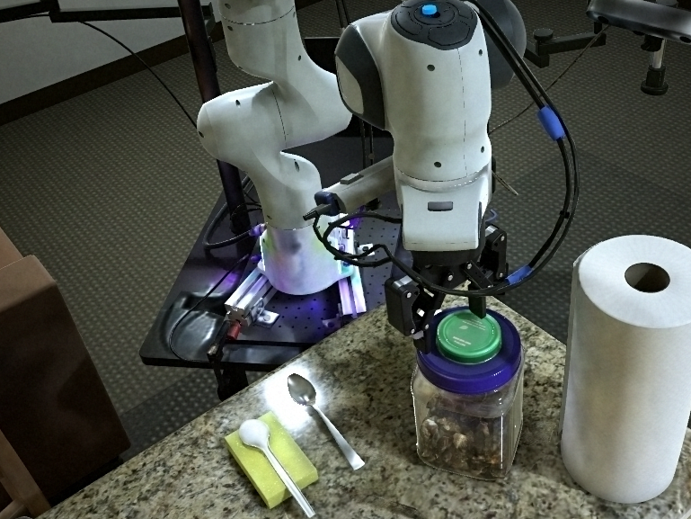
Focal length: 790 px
which one is more distant the metal spoon at column 296, row 390 or the white paper towel roll at column 622, row 387 Answer: The more distant is the metal spoon.
which one is more distant the spot at column 295, row 204 or the white plastic spoon at column 248, row 430 Answer: The more distant is the spot at column 295, row 204.
which one is more distant the spot at column 523, row 299 or the yellow sponge at column 274, row 487 Answer: The more distant is the spot at column 523, row 299.
